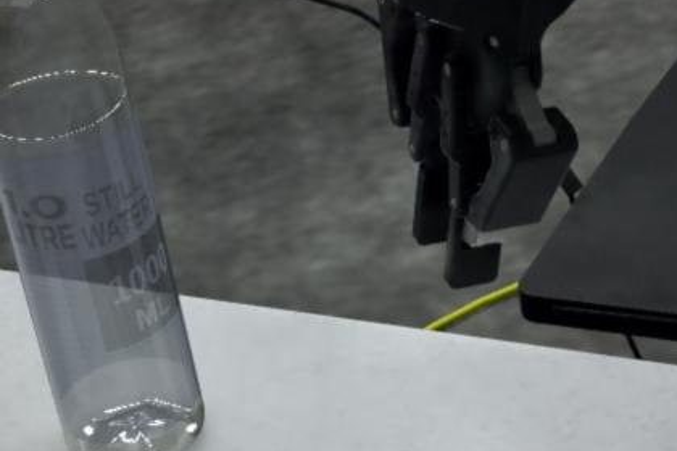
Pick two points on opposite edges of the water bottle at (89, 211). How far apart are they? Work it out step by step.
Physical span ≈ 7.3 cm
Endpoints: (6, 231), (156, 196)
Span in pixels = √((156 − 6)² + (231 − 196)²) = 154 px
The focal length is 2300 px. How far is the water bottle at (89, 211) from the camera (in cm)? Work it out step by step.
Distance = focal length × physical span / span in pixels = 2300 × 7.3 / 154 = 109.0 cm
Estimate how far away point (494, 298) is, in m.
2.793
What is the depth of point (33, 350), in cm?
126.8
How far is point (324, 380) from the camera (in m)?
1.206
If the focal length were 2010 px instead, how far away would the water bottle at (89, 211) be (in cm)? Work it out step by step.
Distance = focal length × physical span / span in pixels = 2010 × 7.3 / 154 = 95.3 cm
